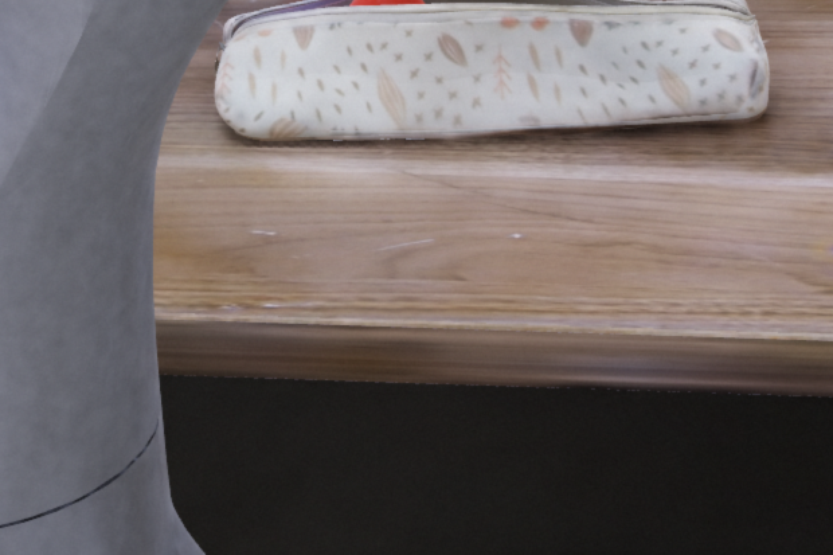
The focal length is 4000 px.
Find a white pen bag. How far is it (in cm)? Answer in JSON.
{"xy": [462, 34], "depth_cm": 150.2}
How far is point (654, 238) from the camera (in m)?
1.45
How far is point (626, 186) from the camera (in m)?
1.48
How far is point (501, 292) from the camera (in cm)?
141.2
